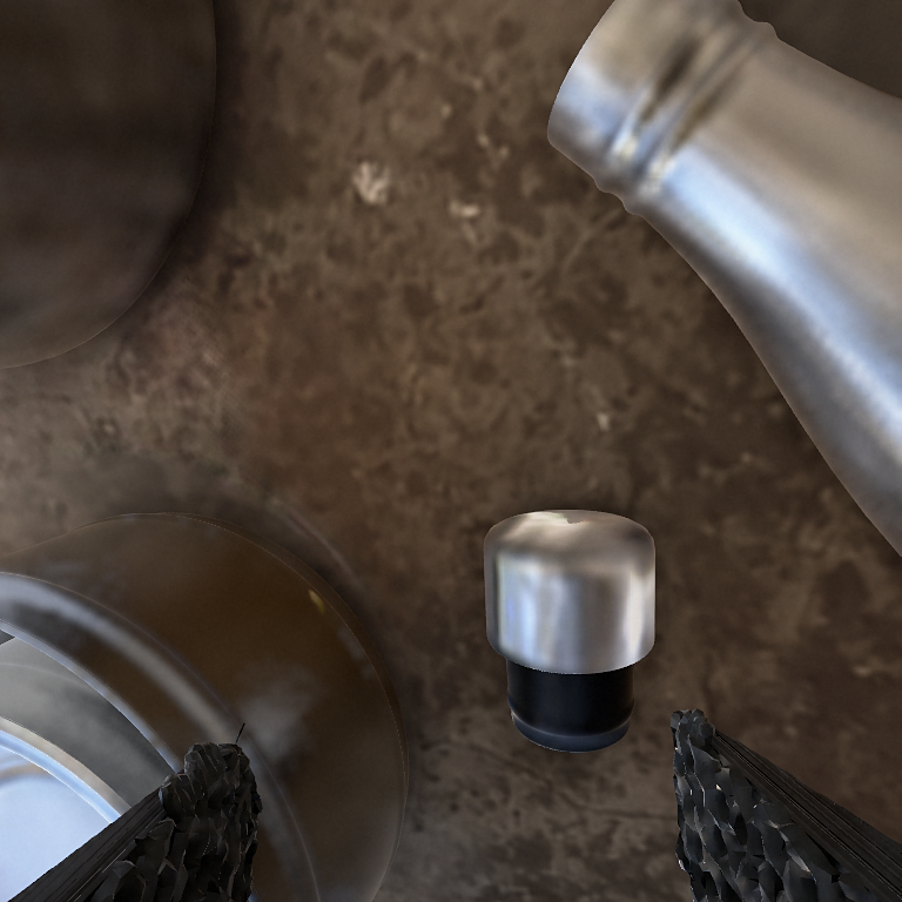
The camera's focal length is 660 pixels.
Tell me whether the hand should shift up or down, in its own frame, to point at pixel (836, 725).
down

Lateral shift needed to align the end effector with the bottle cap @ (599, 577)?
1.1 in right

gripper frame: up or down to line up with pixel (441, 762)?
down

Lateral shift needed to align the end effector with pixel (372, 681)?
0.8 in left

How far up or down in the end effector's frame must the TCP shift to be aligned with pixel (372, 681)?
1.6 in down

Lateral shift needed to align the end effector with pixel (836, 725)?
3.5 in right

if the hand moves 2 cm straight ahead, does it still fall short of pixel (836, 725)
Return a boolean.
true

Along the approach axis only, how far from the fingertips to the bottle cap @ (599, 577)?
1.6 in

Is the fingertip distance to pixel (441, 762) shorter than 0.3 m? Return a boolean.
true

